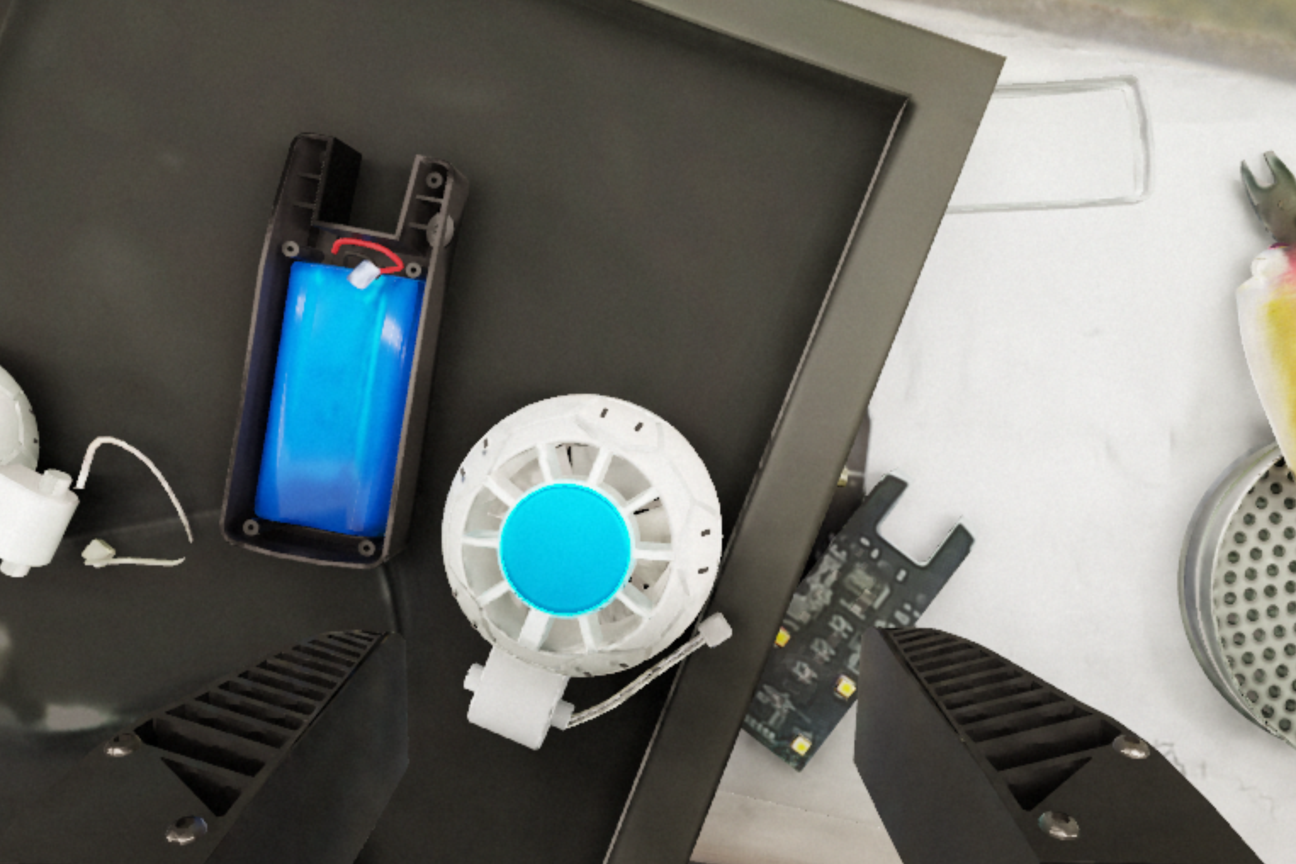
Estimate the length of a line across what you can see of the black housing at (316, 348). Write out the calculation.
Physical span ≈ 4.7 cm
Endpoints: (248, 337), (436, 368)
Apparent span = √((436 - 248)² + (368 - 337)²) = 191 px
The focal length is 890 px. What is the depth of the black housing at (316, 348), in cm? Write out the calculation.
Depth = focal length · physical span / apparent span = 890 · 4.7 / 191 = 21.9 cm
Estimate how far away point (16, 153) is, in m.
0.26
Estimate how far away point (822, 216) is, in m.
0.25
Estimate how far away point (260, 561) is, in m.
0.25
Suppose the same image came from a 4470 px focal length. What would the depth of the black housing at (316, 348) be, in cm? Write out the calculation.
Depth = focal length · physical span / apparent span = 4470 · 4.7 / 191 = 110.0 cm
